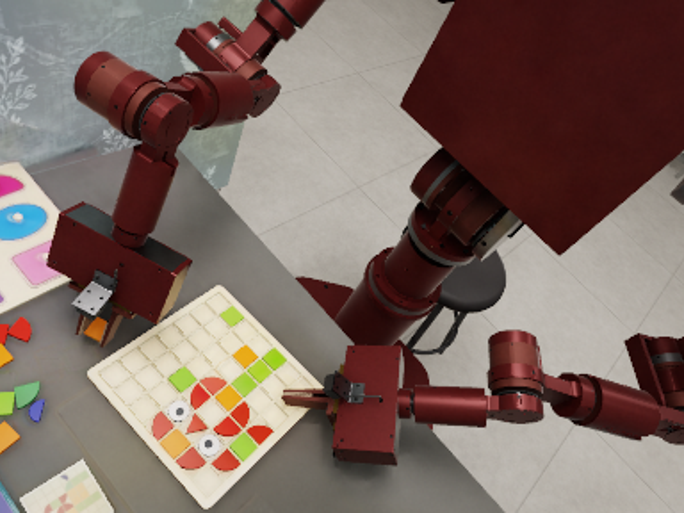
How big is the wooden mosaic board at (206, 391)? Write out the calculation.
Physical span: about 22.2 cm
Opposite edges: (148, 331), (266, 452)
Span in the image = sqrt((266 - 148)^2 + (452 - 331)^2) = 169 px
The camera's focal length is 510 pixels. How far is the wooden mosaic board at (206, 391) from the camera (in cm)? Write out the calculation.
Distance from the camera = focal length * physical span / span in the image = 510 * 22.2 / 169 = 67.0 cm
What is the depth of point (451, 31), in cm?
59.1
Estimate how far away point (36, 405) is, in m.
0.58
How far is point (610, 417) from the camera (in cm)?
62.3
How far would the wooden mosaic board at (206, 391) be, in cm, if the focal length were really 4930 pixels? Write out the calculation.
Distance from the camera = focal length * physical span / span in the image = 4930 * 22.2 / 169 = 647.6 cm
